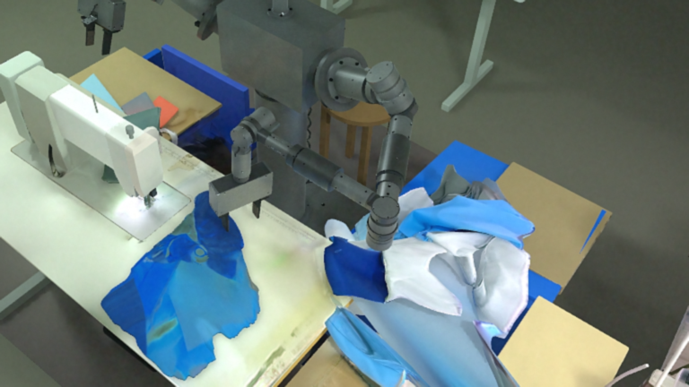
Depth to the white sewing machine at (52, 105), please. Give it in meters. 1.72 m
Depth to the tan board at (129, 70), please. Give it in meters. 2.56 m
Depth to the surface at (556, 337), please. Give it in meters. 1.75 m
